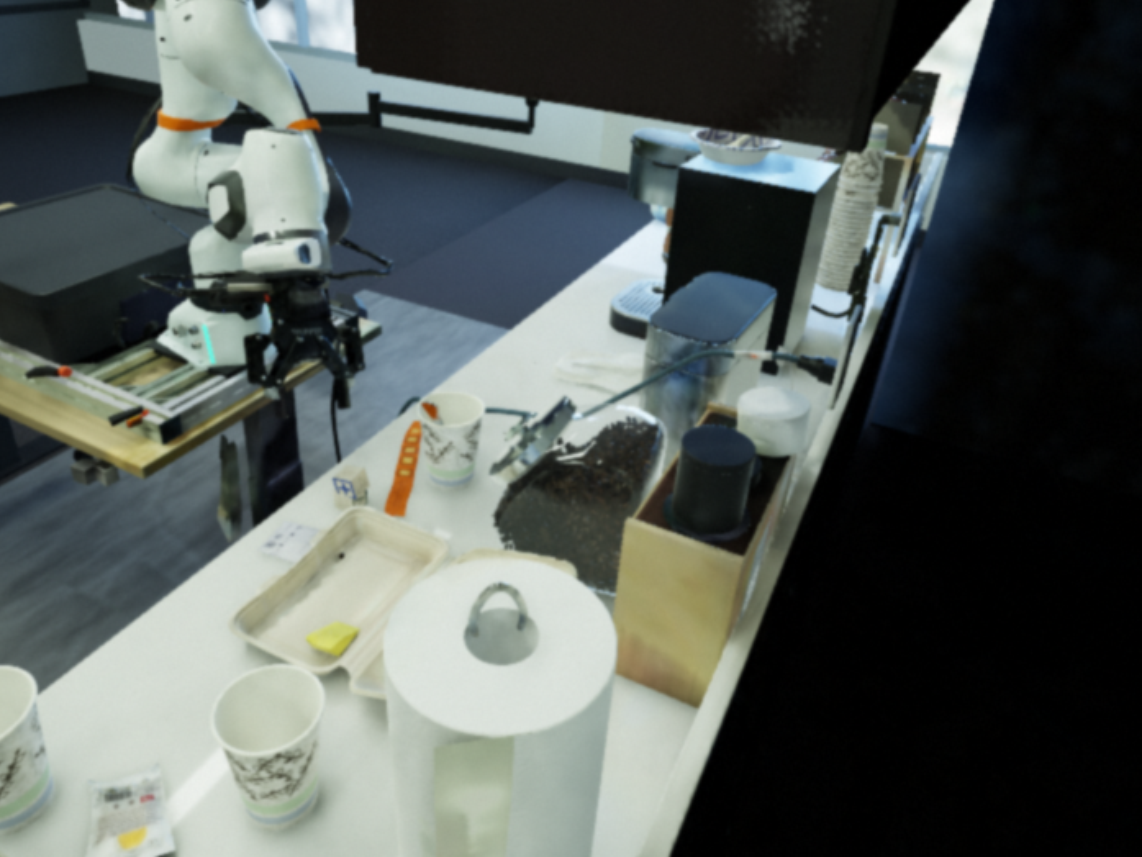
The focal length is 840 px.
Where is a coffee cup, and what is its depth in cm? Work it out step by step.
Position in the image: (446, 449)
Endpoints: (450, 392), (450, 491)
Apparent span = 491 - 392 = 99 px
Real span ≈ 13.3 cm
Distance from the camera = focal length * real span / apparent span = 840 * 13.3 / 99 = 112.8 cm
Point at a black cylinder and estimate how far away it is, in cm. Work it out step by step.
Position in the image: (708, 453)
Endpoints: (699, 540), (730, 429)
Apparent span = sqrt((730 - 699)^2 + (540 - 429)^2) = 115 px
Real span ≈ 10.7 cm
Distance from the camera = focal length * real span / apparent span = 840 * 10.7 / 115 = 78.2 cm
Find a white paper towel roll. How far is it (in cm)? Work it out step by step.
Position in the image: (490, 628)
Endpoints: (386, 708), (611, 708)
Apparent span = 611 - 386 = 225 px
Real span ≈ 12.6 cm
Distance from the camera = focal length * real span / apparent span = 840 * 12.6 / 225 = 47.0 cm
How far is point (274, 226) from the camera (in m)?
0.99
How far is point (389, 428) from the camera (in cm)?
125.6
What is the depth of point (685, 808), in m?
0.65
